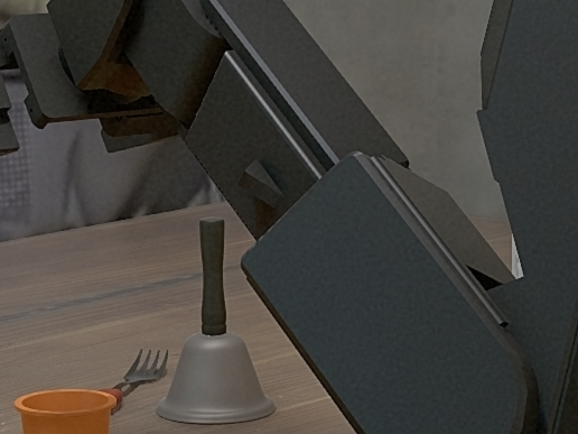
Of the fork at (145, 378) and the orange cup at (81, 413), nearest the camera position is the orange cup.
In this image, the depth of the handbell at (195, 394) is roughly 1.6 meters.
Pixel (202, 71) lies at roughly 1.2 meters from the camera.
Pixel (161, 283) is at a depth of 2.0 meters.
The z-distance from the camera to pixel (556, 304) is 1.1 meters.
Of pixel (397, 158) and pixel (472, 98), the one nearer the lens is pixel (397, 158).
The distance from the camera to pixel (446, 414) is 1.1 meters.
